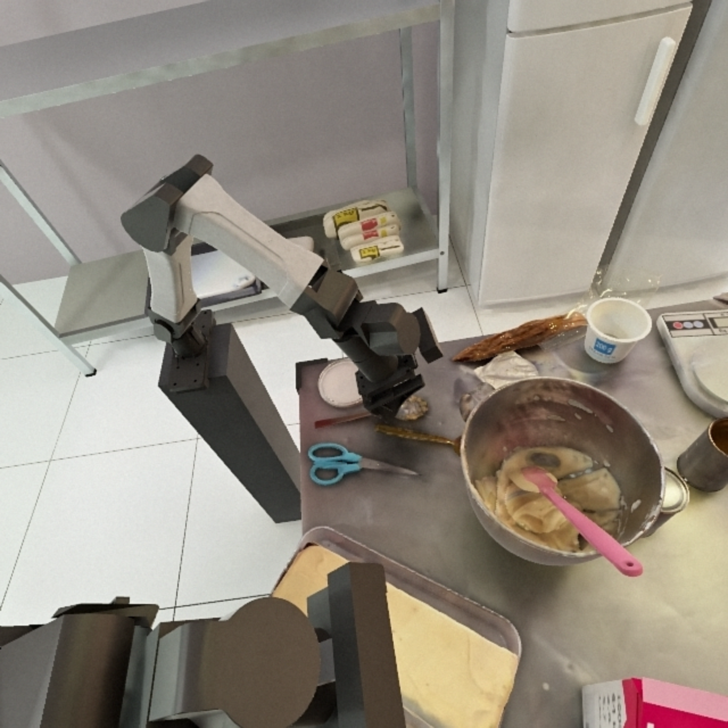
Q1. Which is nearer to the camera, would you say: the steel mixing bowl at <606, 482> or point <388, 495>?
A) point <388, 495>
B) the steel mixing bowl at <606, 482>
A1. B)

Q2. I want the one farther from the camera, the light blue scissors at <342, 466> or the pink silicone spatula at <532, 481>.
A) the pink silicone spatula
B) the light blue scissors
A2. B)

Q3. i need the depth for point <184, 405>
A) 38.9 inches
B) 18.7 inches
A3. A)

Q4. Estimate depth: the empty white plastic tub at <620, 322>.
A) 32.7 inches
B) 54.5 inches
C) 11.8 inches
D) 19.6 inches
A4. A)

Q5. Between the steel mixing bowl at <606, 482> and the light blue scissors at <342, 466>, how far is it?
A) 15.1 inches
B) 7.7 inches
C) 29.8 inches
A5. A)

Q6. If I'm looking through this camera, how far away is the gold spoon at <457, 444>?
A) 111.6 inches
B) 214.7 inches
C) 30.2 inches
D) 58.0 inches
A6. C)

